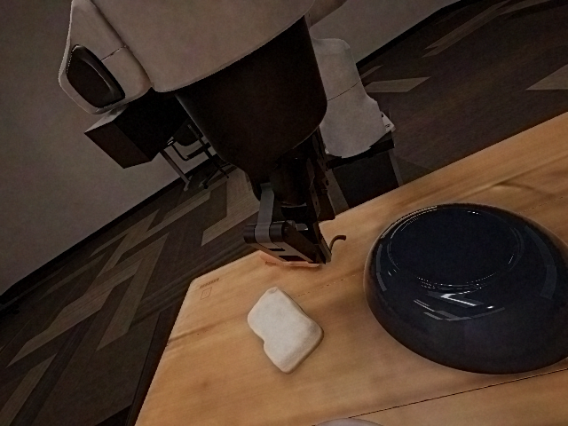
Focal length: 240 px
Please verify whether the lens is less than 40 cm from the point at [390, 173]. No
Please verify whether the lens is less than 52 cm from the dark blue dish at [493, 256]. Yes
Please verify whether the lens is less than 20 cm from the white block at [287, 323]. No
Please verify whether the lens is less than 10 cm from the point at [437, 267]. No
